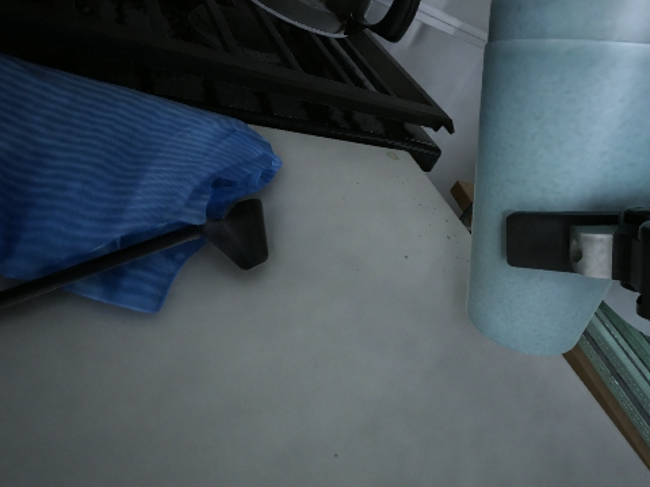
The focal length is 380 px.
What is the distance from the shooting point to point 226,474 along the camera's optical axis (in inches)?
5.29

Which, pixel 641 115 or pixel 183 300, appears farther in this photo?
pixel 183 300

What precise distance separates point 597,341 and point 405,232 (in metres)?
0.359

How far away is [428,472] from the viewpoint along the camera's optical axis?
15.7cm

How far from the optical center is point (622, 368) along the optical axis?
0.421 m

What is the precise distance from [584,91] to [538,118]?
0.016 metres

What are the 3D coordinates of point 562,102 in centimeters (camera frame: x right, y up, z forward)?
(8.0, 4.7, 12.1)

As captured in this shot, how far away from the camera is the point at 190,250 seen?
192mm

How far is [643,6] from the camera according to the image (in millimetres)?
101

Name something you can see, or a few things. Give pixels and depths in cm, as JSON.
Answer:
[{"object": "black coffee scoop", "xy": [234, 240], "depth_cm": 18.4}, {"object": "stove grates", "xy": [88, 30], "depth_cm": 24.1}, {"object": "pale teal cup", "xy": [600, 118], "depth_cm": 11.6}]

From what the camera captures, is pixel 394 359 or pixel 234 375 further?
pixel 394 359

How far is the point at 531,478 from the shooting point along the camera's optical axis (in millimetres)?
171

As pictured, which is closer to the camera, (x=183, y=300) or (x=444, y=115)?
(x=183, y=300)

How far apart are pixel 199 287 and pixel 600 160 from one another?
169mm

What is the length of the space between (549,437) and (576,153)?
0.502ft

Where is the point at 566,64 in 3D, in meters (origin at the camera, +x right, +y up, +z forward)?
(0.078, 0.058, 0.116)

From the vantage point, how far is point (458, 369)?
202mm

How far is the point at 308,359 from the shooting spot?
0.576ft
